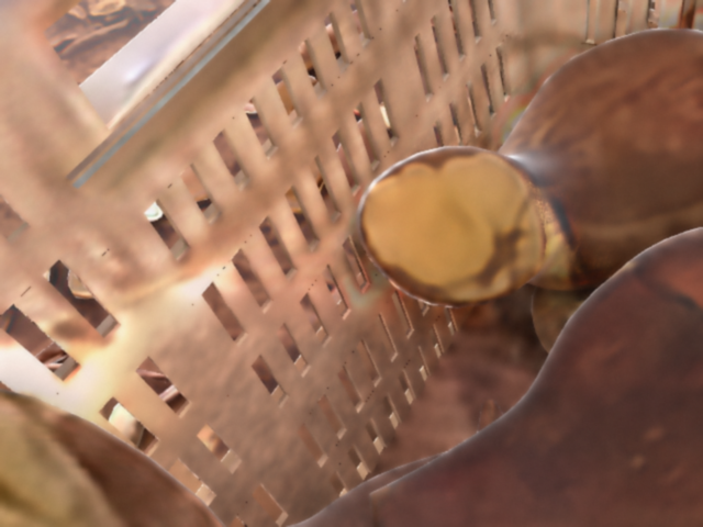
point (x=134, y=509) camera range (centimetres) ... 12.3
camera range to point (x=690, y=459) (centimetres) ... 15.9
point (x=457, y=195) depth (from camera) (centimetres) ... 23.2
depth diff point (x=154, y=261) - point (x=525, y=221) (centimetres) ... -4.9
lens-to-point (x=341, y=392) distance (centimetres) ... 27.0
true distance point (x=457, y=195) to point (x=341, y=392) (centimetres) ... 9.0
